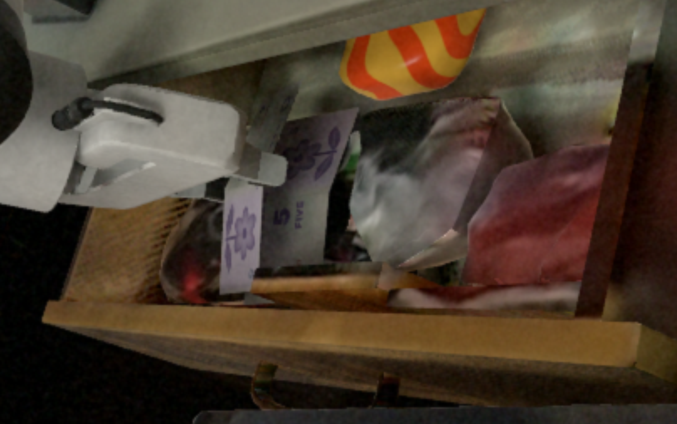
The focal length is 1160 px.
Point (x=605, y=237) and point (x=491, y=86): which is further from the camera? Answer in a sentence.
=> Between point (x=491, y=86) and point (x=605, y=237), the one that lies farther from the camera is point (x=491, y=86).
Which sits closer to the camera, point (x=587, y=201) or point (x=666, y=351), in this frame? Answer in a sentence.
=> Point (x=587, y=201) and point (x=666, y=351) differ in depth, and the closer of them is point (x=666, y=351).
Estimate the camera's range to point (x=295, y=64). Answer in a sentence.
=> In camera coordinates, point (x=295, y=64) has a depth of 33.4 inches.
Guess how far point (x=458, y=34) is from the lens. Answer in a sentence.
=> Seen from the camera, point (x=458, y=34) lies at a depth of 26.0 inches.
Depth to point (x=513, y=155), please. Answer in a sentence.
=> In this image, the depth of point (x=513, y=155) is roughly 22.1 inches.
